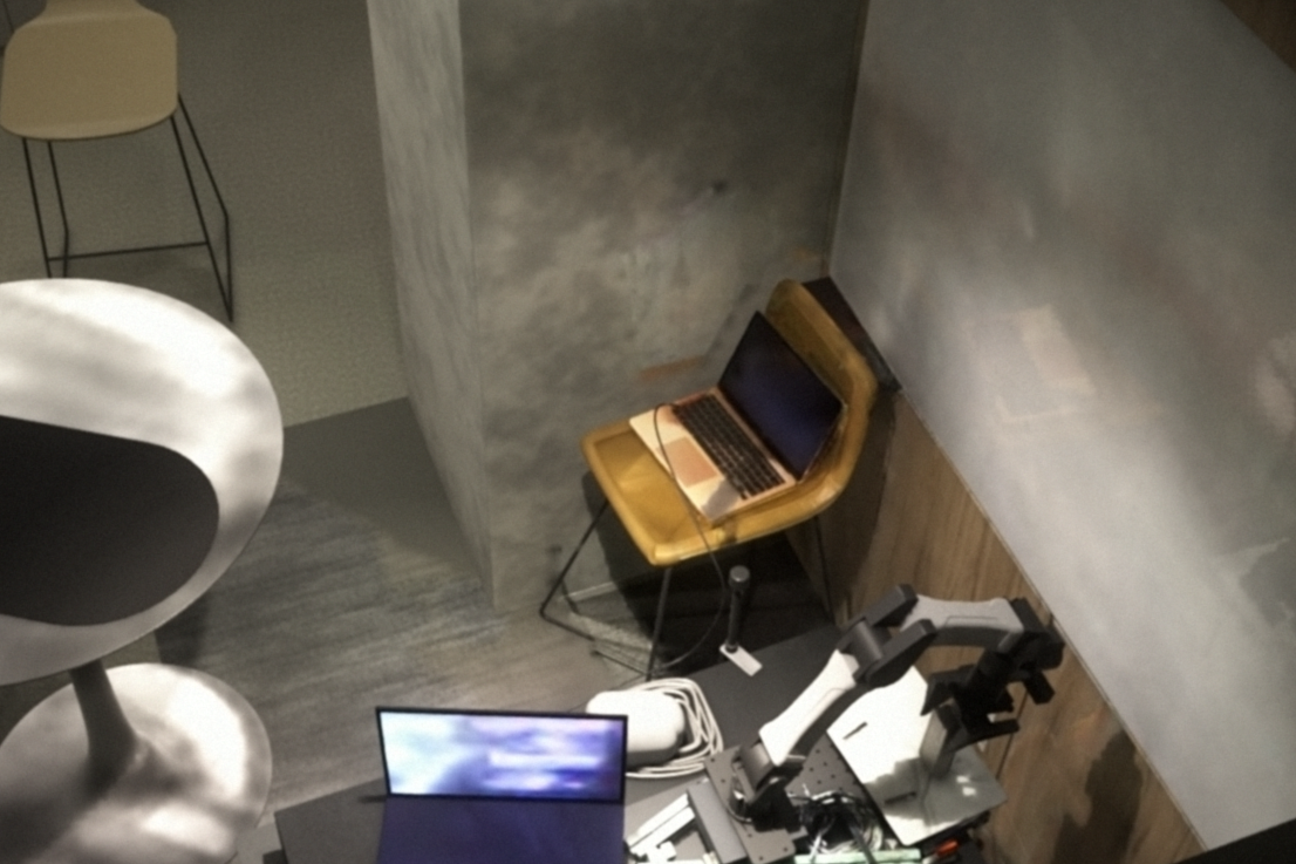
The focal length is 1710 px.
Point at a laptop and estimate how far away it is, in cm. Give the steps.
Location: (459, 857)
Edge pixels: (382, 824), (623, 832)
Size in pixels = √((623 − 382)² + (832 − 824)²) = 241 px
True size ≈ 35.5 cm
Distance from the camera = focal length × true size ÷ size in pixels = 1710 × 35.5 ÷ 241 = 251.9 cm
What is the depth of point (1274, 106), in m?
2.111
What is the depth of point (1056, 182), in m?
2.636
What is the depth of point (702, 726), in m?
2.823
